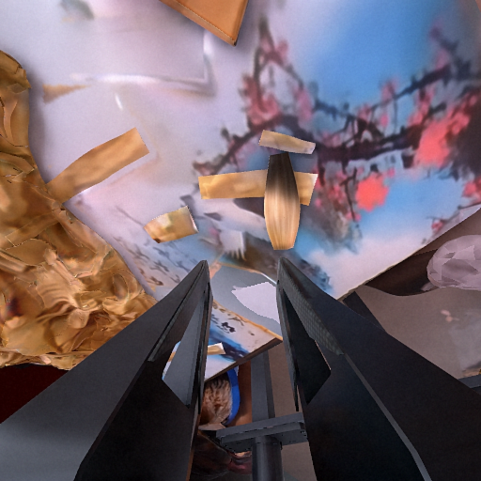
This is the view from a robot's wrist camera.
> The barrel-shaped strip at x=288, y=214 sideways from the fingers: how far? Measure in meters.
In the left-right direction, the barrel-shaped strip at x=288, y=214 is displaced from the claw by 0.046 meters to the right.
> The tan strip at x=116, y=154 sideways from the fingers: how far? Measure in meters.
In the left-right direction, the tan strip at x=116, y=154 is displaced from the claw by 0.104 meters to the left.
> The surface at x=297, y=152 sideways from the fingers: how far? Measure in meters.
In the left-right direction, the surface at x=297, y=152 is displaced from the claw by 0.048 meters to the right.
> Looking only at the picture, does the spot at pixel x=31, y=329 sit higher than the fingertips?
No.
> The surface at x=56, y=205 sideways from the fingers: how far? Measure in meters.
In the left-right direction, the surface at x=56, y=205 is displaced from the claw by 0.174 meters to the left.
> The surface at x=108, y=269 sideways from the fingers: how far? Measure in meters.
In the left-right direction, the surface at x=108, y=269 is displaced from the claw by 0.142 meters to the left.
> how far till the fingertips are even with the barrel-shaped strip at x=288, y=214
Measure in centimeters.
The barrel-shaped strip at x=288, y=214 lies ahead of the gripper tips, along the gripper axis, by 7.7 centimeters.
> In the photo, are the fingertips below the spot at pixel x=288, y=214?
Yes.
